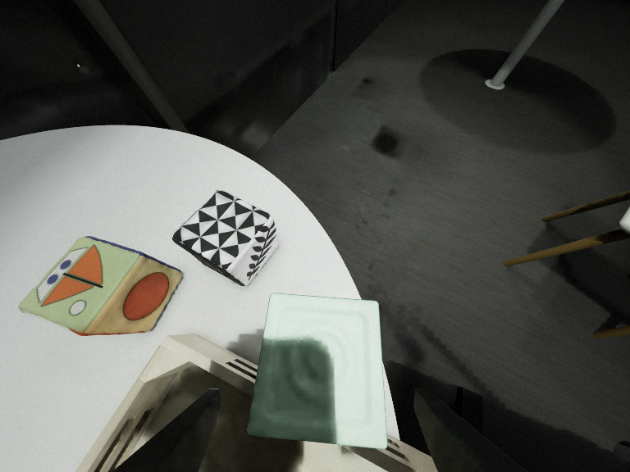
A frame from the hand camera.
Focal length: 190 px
Let's figure out how wide the green block is.
Options: 2in | 1in
2in
Depth estimate for the green block, please.
Options: 3in | 2in | 6in | 1in
3in
